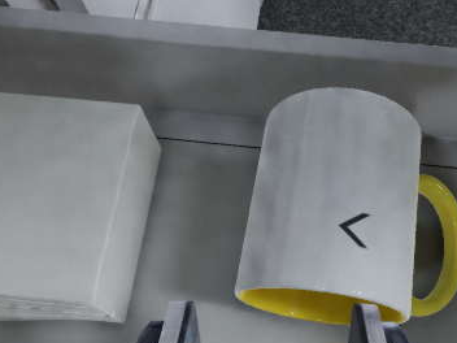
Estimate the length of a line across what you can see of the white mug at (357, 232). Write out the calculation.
Physical size ≈ 12.0 cm
Endpoints: (341, 324), (383, 96)
Apparent size = √((383 - 341)² + (324 - 96)²) = 232 px
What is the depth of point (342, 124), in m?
0.21
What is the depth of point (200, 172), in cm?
29.1
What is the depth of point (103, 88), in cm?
28.9
